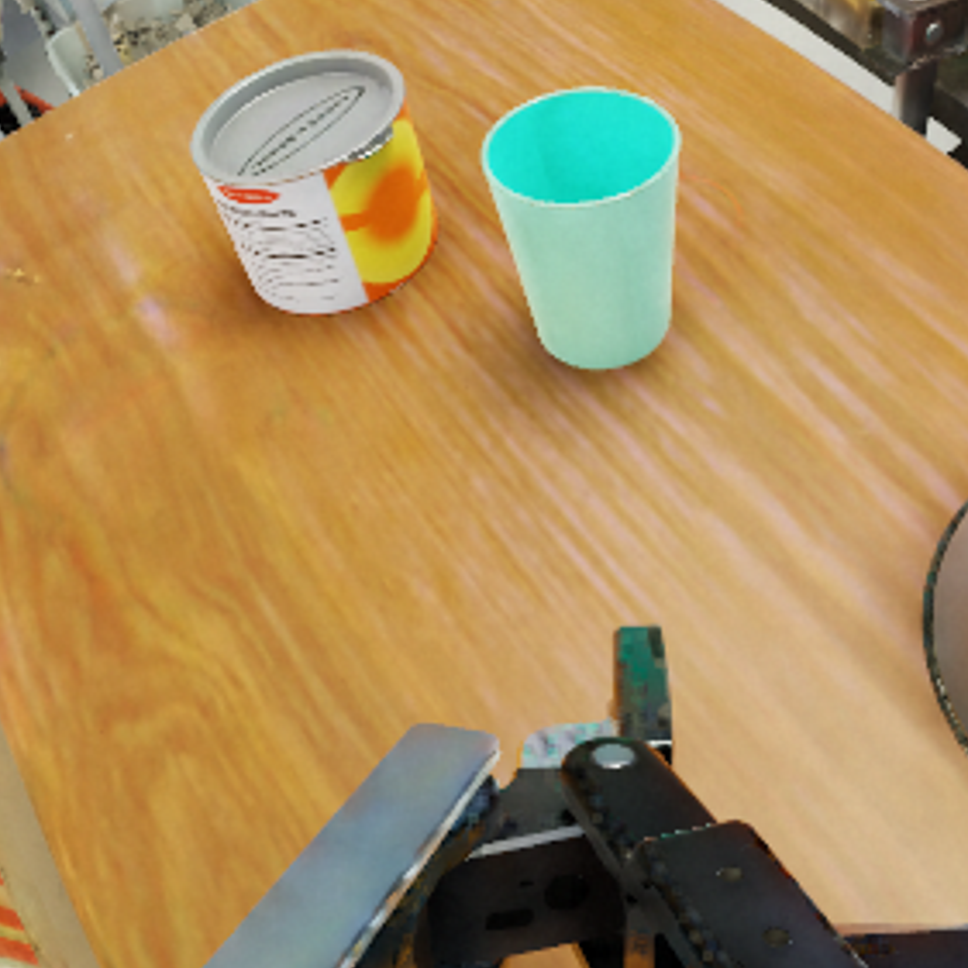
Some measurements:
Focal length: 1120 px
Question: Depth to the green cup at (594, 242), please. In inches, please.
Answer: Around 10.1 inches.

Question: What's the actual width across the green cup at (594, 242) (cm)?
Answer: It's about 4.3 centimetres across.

